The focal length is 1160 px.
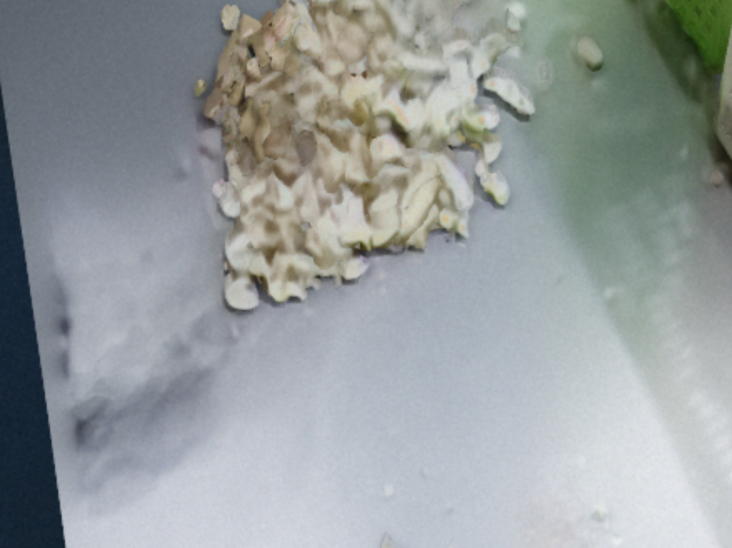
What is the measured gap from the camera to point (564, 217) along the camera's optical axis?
3.069ft

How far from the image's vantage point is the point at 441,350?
857 mm

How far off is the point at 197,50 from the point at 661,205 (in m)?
0.41

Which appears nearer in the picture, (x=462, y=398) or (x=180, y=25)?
(x=462, y=398)

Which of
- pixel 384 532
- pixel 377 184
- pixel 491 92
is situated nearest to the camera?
pixel 384 532

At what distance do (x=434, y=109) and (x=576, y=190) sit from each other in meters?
0.14

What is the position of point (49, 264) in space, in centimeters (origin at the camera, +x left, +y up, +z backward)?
(23.8, 0.8, -87.0)

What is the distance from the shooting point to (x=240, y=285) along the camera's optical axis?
2.845 ft

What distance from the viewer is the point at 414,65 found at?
99.7 cm

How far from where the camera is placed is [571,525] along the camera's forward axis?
0.79 m

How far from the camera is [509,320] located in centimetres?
87.7

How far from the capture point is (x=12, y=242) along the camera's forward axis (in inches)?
68.28

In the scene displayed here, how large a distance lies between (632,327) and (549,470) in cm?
14.1

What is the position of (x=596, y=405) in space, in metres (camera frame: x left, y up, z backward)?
(-0.166, -0.095, -0.843)

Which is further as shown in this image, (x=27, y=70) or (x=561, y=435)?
(x=27, y=70)

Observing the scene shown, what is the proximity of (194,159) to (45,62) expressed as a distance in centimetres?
16.5

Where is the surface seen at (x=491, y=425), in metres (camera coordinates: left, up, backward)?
(-0.089, -0.107, -0.827)

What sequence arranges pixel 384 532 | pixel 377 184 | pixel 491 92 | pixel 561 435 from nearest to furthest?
pixel 384 532, pixel 561 435, pixel 377 184, pixel 491 92

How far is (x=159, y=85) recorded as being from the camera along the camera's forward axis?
977 mm

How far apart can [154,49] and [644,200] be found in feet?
1.43

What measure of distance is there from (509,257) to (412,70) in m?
0.20

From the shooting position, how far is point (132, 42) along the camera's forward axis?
1.00m

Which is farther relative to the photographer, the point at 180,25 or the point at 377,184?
the point at 180,25
